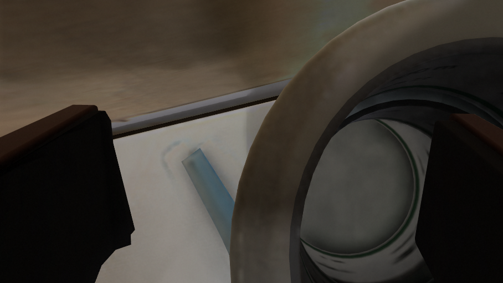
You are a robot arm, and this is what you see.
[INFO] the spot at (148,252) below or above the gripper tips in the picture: Below
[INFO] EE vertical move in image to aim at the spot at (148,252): Down
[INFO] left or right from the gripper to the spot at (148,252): Left
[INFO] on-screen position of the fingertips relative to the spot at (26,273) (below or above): Above
